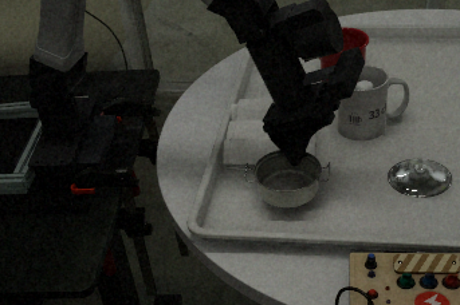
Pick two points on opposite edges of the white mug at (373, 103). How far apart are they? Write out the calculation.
Real size ~ 11.6 cm
Opposite edges: (351, 138), (391, 77)
Size in the image = sqrt((391 - 351)**2 + (138 - 77)**2) = 73 px
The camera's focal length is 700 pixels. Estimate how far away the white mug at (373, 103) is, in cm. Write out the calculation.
Depth = focal length * real size / size in the image = 700 * 11.6 / 73 = 111.2 cm
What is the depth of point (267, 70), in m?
0.93
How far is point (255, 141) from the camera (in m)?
1.12
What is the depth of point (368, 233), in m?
0.98
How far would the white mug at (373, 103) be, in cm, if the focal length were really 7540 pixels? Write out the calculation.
Depth = focal length * real size / size in the image = 7540 * 11.6 / 73 = 1198.1 cm
